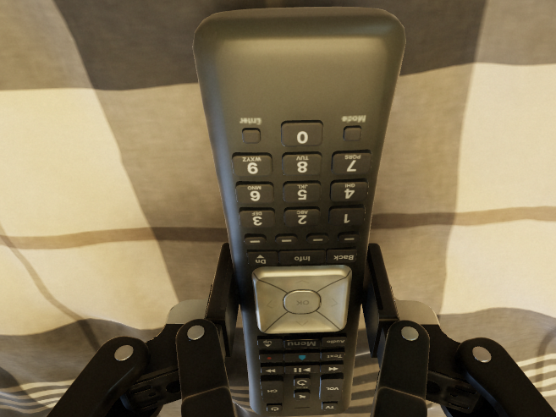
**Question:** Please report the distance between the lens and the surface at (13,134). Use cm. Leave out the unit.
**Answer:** 17.1

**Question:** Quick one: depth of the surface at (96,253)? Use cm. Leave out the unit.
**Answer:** 20.8

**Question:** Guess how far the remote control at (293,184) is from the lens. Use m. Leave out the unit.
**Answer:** 0.107

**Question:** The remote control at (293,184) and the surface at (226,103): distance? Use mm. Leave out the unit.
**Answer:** 28

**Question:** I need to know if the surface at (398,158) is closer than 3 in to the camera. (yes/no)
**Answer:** No.

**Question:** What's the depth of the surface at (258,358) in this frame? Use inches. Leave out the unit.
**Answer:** 6.4

